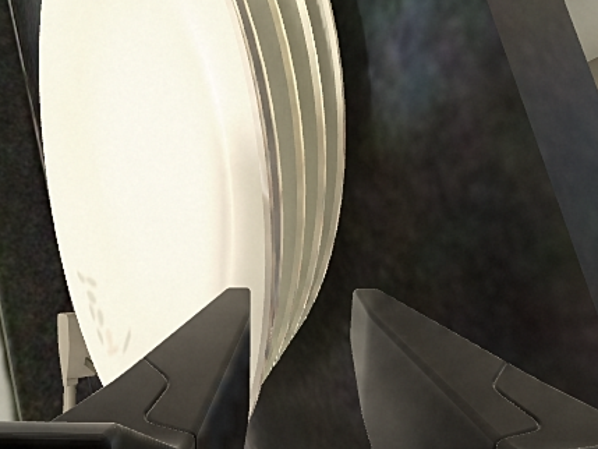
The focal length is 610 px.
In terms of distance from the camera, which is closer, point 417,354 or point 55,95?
point 417,354

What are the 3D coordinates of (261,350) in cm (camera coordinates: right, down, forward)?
(-0.9, 2.8, 13.6)

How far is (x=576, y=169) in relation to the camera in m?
0.143

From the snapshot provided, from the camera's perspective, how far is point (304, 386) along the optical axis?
22.6 centimetres

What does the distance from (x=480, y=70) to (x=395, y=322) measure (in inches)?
3.18

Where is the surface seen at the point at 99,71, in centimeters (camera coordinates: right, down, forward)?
(-8.0, -6.1, 23.5)

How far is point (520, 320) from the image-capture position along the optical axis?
0.486 ft

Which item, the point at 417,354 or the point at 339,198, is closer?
the point at 417,354

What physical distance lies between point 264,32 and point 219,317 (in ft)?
0.287

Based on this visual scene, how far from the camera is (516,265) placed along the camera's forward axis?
14.7 centimetres

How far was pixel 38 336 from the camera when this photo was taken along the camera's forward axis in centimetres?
47.2

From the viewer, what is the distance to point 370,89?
175mm

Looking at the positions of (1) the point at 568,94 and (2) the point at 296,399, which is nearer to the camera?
(1) the point at 568,94

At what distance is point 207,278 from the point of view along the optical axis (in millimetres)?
182

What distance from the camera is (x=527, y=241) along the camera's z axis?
0.471 feet

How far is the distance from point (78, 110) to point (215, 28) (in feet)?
0.476

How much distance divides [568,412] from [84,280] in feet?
0.780
